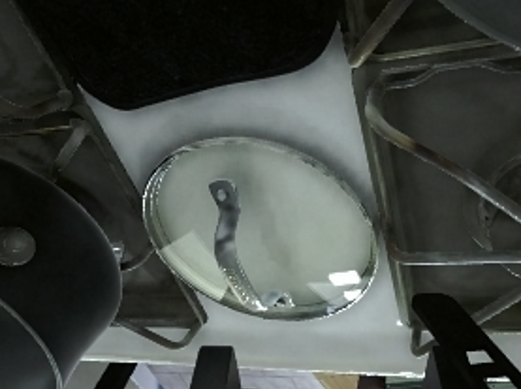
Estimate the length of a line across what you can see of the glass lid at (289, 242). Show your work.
Real size ≈ 16.8 cm
Edge pixels: (150, 173), (372, 283)
Apparent size = sqrt((372 - 150)^2 + (283 - 173)^2) = 248 px
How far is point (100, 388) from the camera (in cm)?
152.1
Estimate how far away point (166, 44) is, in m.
0.24
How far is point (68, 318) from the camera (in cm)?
26.7
